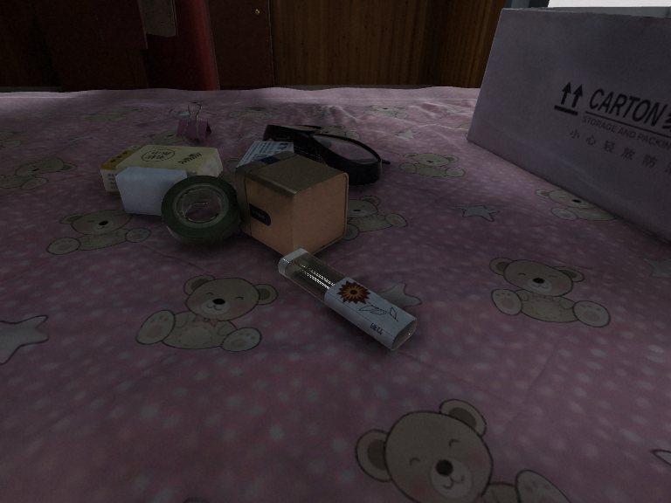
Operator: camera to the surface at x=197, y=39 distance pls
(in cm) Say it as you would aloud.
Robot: sixty-five centimetres
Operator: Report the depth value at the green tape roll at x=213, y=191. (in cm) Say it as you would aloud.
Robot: twenty-five centimetres
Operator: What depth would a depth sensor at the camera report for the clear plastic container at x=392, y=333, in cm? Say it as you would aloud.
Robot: seventeen centimetres
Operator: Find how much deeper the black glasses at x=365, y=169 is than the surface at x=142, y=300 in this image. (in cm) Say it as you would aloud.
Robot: eleven centimetres
